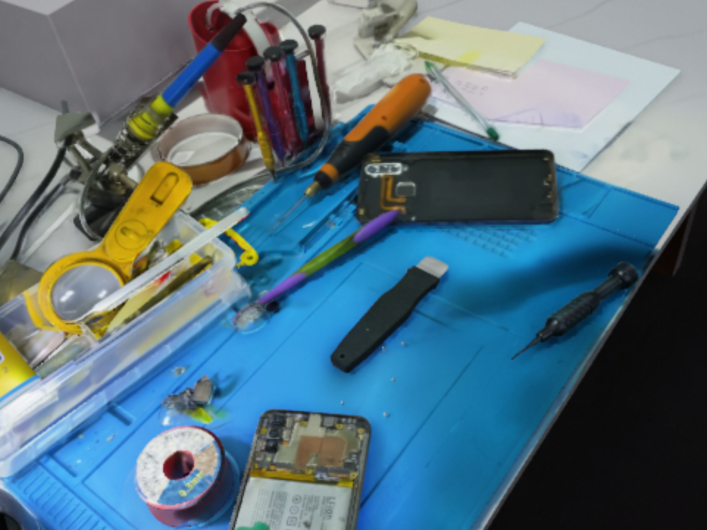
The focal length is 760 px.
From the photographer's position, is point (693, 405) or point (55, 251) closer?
point (55, 251)

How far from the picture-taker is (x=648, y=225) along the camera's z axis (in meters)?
0.587

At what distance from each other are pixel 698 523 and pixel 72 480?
0.975m

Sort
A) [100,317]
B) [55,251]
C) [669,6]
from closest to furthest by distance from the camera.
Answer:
[100,317]
[55,251]
[669,6]

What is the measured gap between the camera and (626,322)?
1397 mm

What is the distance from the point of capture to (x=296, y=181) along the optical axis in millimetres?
672

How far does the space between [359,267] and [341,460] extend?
0.558ft

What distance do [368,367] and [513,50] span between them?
41.5cm

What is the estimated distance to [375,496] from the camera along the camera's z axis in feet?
1.498

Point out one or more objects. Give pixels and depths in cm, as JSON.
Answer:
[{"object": "white paper sheet", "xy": [641, 90], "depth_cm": 70.8}, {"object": "yellow magnifier", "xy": [81, 278], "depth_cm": 54.6}, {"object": "brown tape roll", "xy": [203, 121], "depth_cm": 73.1}, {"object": "black screwdriver", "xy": [588, 304], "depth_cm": 52.2}, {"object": "pink paper note", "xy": [584, 91], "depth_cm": 71.4}]

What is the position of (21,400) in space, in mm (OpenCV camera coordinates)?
(-208, 85, 469)

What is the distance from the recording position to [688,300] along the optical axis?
1416mm

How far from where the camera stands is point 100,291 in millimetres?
546

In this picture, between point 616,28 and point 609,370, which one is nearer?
point 616,28

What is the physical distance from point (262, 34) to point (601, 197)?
0.327 metres

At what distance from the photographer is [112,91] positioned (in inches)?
30.31

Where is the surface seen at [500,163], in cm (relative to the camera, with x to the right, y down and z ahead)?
(12.5, -8.6, 64.5)

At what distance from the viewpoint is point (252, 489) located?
1.505 feet
